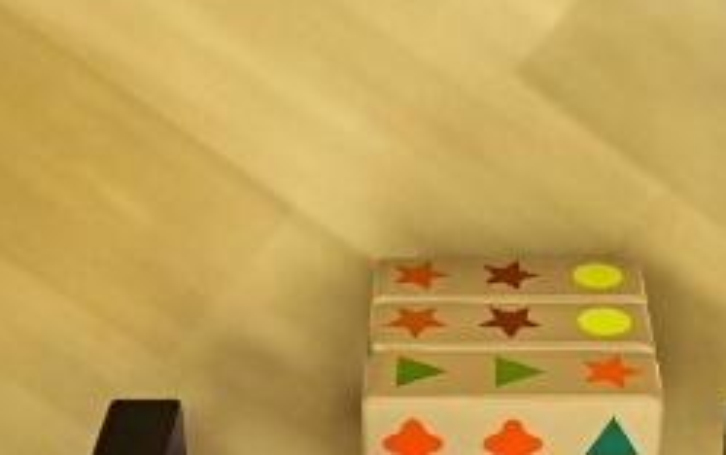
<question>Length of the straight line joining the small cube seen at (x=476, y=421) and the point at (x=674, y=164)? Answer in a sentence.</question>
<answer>The point at (x=674, y=164) lies at a distance from the small cube seen at (x=476, y=421) of about 4.0 centimetres.</answer>
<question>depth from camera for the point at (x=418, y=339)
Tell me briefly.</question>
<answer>The camera depth at the point at (x=418, y=339) is 17.8 centimetres.</answer>
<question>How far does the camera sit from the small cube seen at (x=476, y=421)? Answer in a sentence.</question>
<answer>The photo places the small cube seen at (x=476, y=421) at a depth of 16.9 centimetres.</answer>
